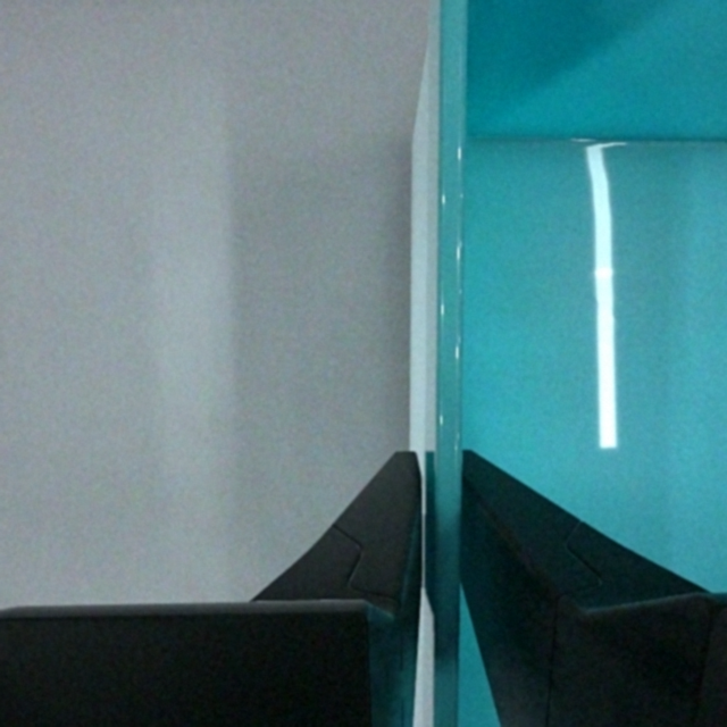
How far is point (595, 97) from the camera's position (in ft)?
0.50

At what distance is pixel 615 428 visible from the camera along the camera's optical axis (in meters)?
0.18

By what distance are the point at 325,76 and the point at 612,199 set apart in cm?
9.3

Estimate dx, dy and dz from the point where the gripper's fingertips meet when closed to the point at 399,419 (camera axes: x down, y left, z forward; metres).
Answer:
(-0.004, 0.001, 0.075)

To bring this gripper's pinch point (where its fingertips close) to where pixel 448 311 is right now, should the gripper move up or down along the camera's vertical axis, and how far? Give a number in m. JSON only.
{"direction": "up", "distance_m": 0.028}

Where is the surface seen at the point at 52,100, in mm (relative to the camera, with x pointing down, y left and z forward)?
(-77, 91, 175)

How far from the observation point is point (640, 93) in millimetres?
149

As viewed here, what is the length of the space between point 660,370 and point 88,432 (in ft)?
0.57

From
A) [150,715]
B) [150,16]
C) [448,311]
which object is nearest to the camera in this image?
[150,715]

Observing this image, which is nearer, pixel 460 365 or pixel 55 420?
pixel 460 365

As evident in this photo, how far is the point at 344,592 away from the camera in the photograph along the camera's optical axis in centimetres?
6.0

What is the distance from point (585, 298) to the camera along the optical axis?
7.03 inches

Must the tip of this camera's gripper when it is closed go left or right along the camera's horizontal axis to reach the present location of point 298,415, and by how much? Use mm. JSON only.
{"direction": "left", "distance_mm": 33}

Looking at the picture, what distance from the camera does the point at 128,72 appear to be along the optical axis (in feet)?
0.58

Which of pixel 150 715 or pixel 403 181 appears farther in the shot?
pixel 403 181

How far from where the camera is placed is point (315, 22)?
0.18 metres

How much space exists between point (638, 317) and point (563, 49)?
0.08 m

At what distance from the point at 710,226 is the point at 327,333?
11.8 cm

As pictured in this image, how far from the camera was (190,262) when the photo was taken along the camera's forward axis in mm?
180

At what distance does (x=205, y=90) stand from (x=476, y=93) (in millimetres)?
81

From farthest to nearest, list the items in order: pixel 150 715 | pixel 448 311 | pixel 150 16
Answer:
pixel 150 16, pixel 448 311, pixel 150 715

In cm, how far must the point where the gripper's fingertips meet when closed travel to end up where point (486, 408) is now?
7.3

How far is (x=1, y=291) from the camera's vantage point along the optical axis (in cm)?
17.8

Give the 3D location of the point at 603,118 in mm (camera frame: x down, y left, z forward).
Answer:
(-67, -65, 163)

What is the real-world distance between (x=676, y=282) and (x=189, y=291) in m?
0.15

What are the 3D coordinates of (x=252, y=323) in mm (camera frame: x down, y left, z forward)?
(-12, 34, 182)
